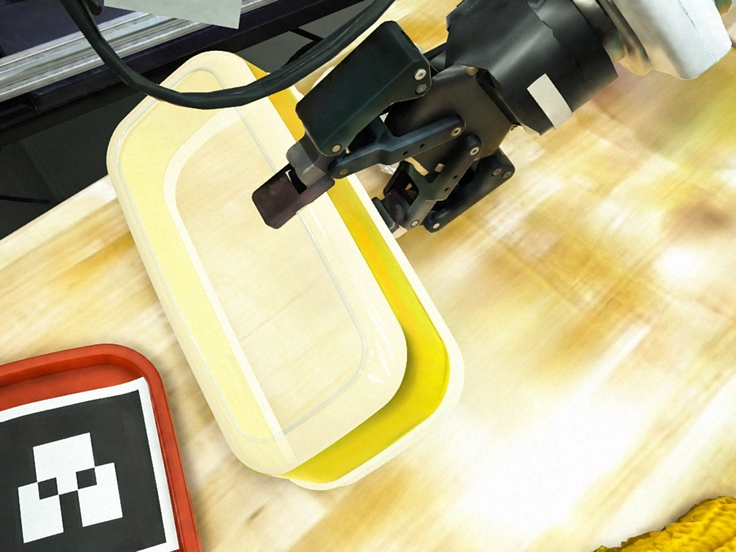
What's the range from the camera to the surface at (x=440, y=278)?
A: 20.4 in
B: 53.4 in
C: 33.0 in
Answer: A
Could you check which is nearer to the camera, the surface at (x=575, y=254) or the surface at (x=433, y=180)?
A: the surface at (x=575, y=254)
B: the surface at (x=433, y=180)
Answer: B
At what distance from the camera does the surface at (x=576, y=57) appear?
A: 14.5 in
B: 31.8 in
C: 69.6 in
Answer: A
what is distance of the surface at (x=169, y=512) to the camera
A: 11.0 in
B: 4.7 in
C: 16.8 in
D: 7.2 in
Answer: C
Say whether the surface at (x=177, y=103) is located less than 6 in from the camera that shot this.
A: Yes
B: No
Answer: B
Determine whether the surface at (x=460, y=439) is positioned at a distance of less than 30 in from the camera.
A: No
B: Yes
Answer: B
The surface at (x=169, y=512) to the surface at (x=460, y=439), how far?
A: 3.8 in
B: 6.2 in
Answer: B
